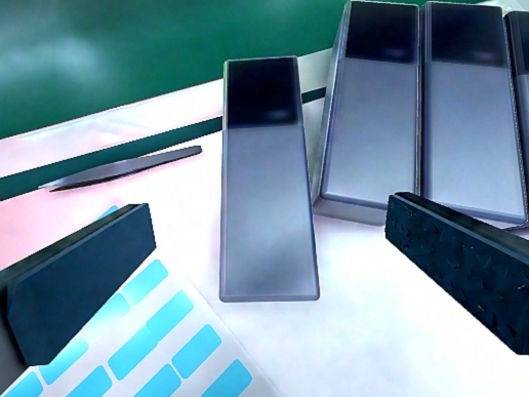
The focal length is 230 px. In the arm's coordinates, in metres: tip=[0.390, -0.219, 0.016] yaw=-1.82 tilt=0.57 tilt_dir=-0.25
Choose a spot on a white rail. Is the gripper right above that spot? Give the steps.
White rail: pixel (62, 144)
Where the gripper would land: (267, 233)
Error right in the image: about -0.180 m
Error up in the image: about 0.094 m
Image right, in the arm's axes = (cos(yaw), sin(yaw)) = (cos(-1.82), sin(-1.82)) = (-0.247, -0.969)
Image up, in the arm's axes = (-sin(yaw), cos(yaw)) = (0.969, -0.247)
Move = error right * image right + error up * image up = -0.180 * (-0.247, -0.969) + 0.094 * (0.969, -0.247) = (0.136, 0.151) m
Target = tip + move = (0.390, -0.219) + (0.136, 0.151) = (0.526, -0.068) m
Length of the move = sqrt(0.136^2 + 0.151^2) = 0.203 m
Lined up (within 0.02 m)? 0.203 >= 0.02, so no
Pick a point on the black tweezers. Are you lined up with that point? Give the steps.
Black tweezers: pixel (147, 163)
Where the gripper would land: (267, 233)
Error right in the image: about -0.094 m
Error up in the image: about 0.065 m
Image right, in the arm's axes = (cos(yaw), sin(yaw)) = (cos(-1.82), sin(-1.82)) = (-0.247, -0.969)
Image up, in the arm's axes = (-sin(yaw), cos(yaw)) = (0.969, -0.247)
Move = error right * image right + error up * image up = -0.094 * (-0.247, -0.969) + 0.065 * (0.969, -0.247) = (0.086, 0.075) m
Target = tip + move = (0.390, -0.219) + (0.086, 0.075) = (0.476, -0.144) m
Length of the move = sqrt(0.086^2 + 0.075^2) = 0.114 m
Lined up (within 0.02 m)? 0.114 >= 0.02, so no
